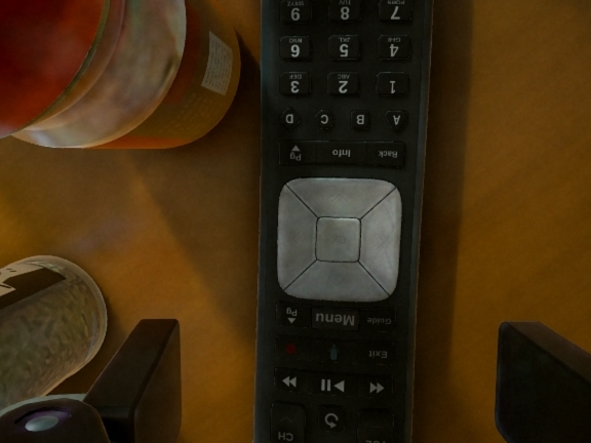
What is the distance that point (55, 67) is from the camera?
73 millimetres

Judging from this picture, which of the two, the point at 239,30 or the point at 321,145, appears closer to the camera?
the point at 321,145

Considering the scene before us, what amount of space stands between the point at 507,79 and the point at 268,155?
7.8 cm

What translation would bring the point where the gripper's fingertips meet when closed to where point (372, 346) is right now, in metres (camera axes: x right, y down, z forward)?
(0.015, 0.008, 0.050)

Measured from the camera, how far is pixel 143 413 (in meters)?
0.071

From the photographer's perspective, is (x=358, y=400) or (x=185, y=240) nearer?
(x=358, y=400)

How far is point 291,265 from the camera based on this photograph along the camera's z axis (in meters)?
0.159

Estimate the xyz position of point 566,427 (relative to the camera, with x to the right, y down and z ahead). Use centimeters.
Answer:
(3.9, 3.0, 8.1)

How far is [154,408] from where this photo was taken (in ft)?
0.257

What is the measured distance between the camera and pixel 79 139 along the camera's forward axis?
0.113 m

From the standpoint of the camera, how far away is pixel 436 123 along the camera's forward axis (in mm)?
176

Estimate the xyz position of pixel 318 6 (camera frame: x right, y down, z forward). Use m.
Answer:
(0.006, -0.058, 0.149)

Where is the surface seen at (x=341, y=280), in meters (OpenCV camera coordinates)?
(0.013, 0.017, 0.158)

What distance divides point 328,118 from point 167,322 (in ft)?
0.256

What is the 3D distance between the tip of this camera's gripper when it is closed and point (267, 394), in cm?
6.5

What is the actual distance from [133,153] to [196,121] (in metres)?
0.042

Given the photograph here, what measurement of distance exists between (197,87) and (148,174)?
0.060 meters

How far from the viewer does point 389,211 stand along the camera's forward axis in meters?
0.155

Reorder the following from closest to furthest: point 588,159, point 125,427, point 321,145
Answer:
point 125,427 → point 321,145 → point 588,159

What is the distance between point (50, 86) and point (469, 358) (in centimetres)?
15.6

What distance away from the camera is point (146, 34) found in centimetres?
10.3

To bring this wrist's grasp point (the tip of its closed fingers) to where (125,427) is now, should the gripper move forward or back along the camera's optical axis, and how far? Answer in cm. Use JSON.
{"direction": "back", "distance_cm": 4.4}

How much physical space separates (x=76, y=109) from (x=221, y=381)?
0.405 feet

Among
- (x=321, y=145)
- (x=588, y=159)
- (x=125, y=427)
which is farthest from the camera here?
(x=588, y=159)

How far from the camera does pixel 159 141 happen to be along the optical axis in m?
0.148

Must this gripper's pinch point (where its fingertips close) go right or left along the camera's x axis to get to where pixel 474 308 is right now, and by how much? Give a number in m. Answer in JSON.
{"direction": "right", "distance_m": 0.050}

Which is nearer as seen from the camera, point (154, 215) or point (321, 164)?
point (321, 164)
